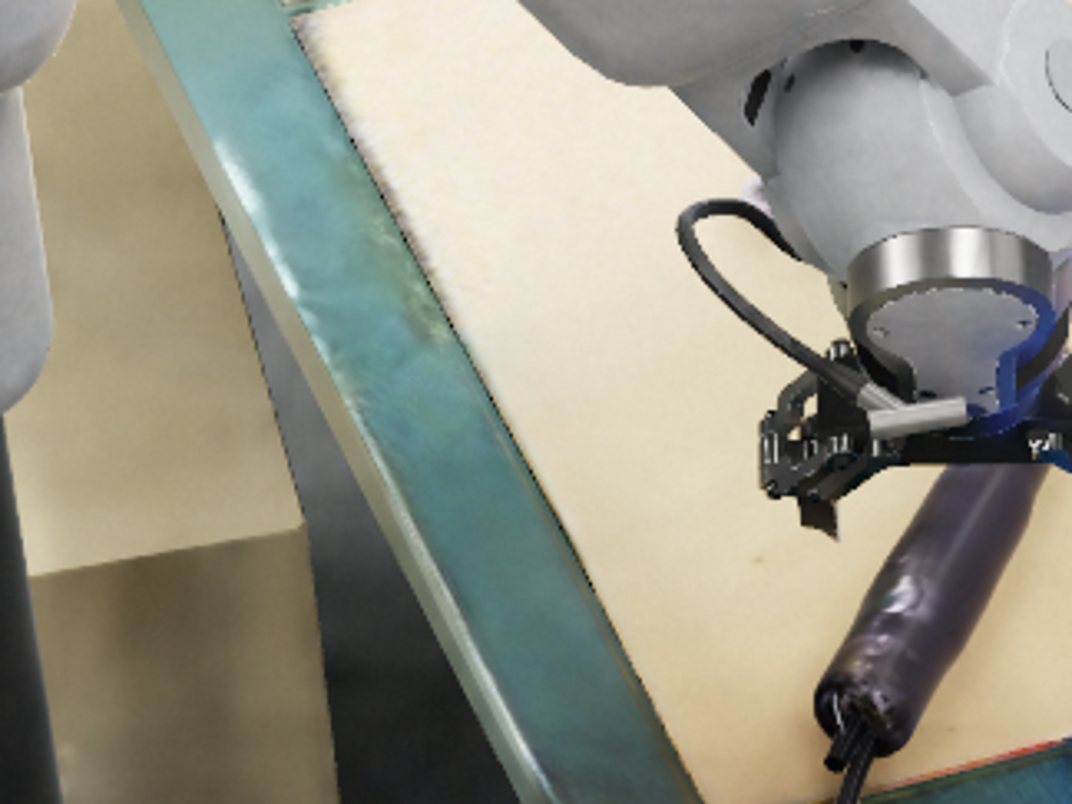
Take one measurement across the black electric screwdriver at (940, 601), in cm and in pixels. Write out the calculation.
Actual span ~ 3.9 cm
Endpoints: (880, 569), (978, 622)
Span in pixels = sqrt((978 - 880)**2 + (622 - 569)**2) = 111 px
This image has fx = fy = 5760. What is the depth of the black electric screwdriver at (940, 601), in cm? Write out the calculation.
Distance = focal length * actual span / span in pixels = 5760 * 3.9 / 111 = 202.4 cm
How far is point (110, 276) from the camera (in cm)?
277.6
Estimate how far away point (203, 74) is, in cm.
235.6
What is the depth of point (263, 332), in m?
3.510
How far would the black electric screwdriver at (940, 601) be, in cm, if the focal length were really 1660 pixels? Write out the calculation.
Distance = focal length * actual span / span in pixels = 1660 * 3.9 / 111 = 58.3 cm
